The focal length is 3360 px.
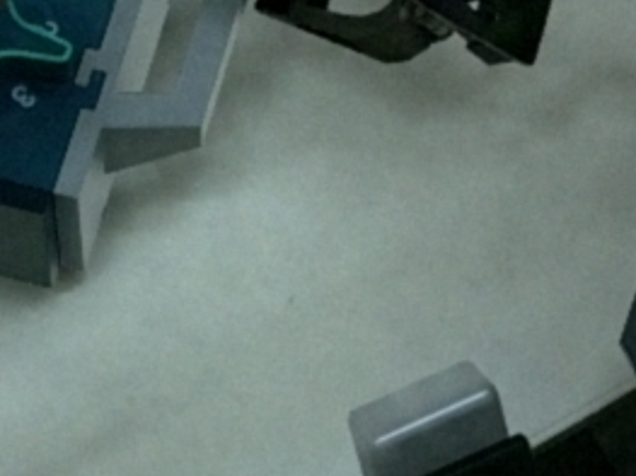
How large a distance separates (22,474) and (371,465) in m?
0.38

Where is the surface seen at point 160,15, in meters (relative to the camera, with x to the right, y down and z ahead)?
(-0.064, -0.091, 1.368)

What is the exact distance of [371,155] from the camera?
137.5cm

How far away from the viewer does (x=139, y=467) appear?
131.9 centimetres

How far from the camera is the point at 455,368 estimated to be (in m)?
0.98

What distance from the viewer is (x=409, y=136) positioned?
54.28 inches

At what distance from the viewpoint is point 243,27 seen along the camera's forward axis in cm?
139.6

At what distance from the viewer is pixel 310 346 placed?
1.34 meters

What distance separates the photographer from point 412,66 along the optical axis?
54.78 inches

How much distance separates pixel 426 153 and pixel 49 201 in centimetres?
18.0

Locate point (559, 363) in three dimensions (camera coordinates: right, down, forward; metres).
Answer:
(0.096, 0.050, 1.341)

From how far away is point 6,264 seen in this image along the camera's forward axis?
132.4cm

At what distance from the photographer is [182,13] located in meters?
1.40

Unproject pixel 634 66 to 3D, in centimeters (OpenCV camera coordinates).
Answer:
(13.2, -7.1, 139.4)
